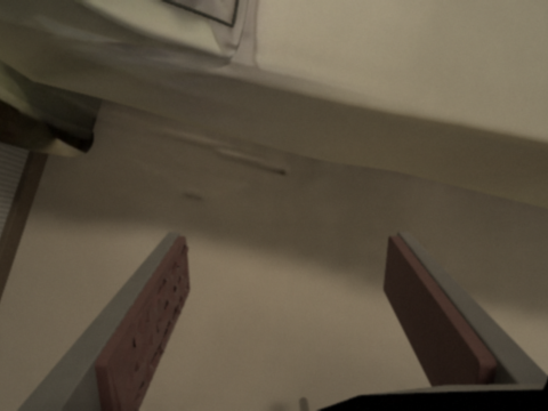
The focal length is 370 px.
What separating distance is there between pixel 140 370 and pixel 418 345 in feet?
0.207

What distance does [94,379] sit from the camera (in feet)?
0.201

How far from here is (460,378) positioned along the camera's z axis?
67 millimetres

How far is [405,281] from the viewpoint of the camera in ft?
0.315

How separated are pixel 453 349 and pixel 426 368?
1.6cm

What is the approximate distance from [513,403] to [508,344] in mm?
59

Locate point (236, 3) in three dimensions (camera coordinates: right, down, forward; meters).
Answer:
(-0.040, -0.222, 0.405)

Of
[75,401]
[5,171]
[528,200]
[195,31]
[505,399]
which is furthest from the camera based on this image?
[5,171]

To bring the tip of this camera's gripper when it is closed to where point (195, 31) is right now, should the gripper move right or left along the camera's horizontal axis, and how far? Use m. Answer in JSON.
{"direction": "left", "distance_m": 0.087}

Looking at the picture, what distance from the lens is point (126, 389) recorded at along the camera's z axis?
69 millimetres

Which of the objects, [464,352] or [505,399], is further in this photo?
[464,352]

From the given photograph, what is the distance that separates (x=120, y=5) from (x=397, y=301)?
0.387 metres

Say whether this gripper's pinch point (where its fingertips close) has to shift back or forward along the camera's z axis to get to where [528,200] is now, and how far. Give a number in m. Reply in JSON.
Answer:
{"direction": "forward", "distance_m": 0.657}

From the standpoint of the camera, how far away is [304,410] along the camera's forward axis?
68.9 cm

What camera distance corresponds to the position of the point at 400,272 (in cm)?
10.0

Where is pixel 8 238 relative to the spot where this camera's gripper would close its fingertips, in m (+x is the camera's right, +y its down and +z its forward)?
(-0.639, 0.060, 0.772)

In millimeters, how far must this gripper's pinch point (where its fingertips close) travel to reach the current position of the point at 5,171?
962

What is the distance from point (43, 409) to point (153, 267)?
0.042 metres

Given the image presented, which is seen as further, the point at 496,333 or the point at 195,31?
the point at 195,31

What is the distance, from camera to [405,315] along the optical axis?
0.096 metres

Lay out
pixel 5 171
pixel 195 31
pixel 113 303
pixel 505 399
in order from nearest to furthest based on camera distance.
pixel 505 399, pixel 113 303, pixel 195 31, pixel 5 171

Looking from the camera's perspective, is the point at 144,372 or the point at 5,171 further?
the point at 5,171

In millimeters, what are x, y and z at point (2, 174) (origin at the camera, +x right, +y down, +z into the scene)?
(-615, -71, 841)

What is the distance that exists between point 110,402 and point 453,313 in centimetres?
6.6

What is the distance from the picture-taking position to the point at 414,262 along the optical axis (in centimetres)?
9.4

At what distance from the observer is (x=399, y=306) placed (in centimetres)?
10.1

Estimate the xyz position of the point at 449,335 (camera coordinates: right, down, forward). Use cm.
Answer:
(3.4, 2.5, 7.1)
